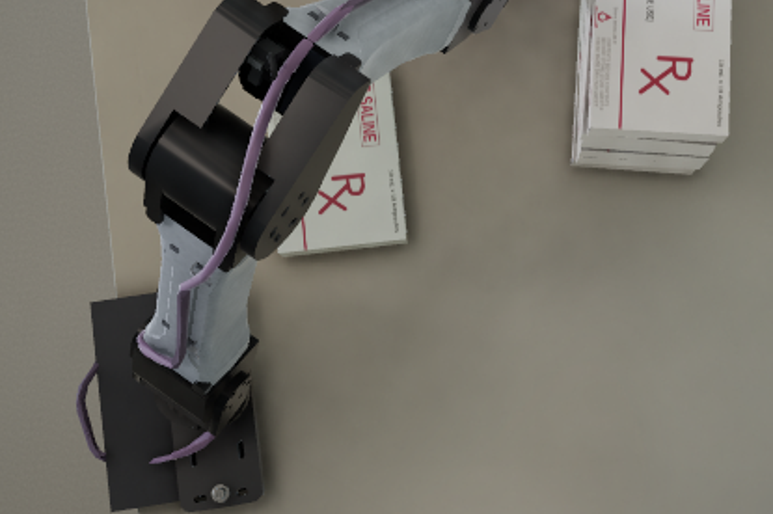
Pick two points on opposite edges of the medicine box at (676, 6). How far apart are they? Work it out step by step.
Actual size: about 11.3 cm
Edges: (592, 3), (729, 9)
Size in the image = sqrt((729 - 592)^2 + (9 - 3)^2) = 137 px
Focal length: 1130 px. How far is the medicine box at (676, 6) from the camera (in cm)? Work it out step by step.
Depth = focal length * actual size / size in the image = 1130 * 11.3 / 137 = 93.2 cm
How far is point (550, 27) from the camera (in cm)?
106.7
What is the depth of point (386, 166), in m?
1.012
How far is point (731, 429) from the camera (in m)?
1.014
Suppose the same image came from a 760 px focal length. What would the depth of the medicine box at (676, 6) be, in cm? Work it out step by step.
Depth = focal length * actual size / size in the image = 760 * 11.3 / 137 = 62.7 cm
